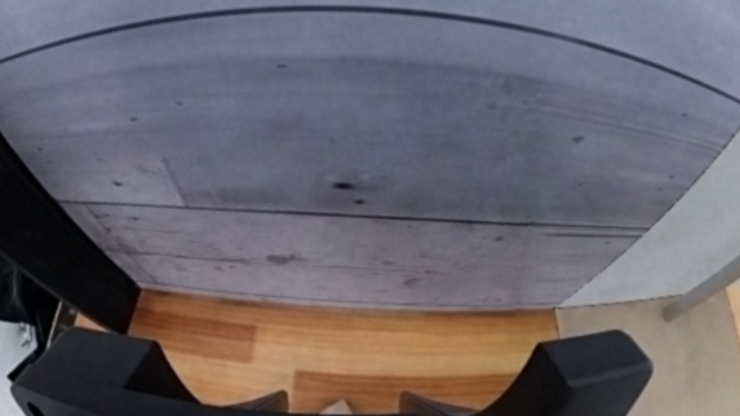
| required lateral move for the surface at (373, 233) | right |
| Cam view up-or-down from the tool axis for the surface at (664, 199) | up |
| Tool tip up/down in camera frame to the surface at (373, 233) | up |
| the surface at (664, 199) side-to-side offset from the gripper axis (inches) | right: 6 |
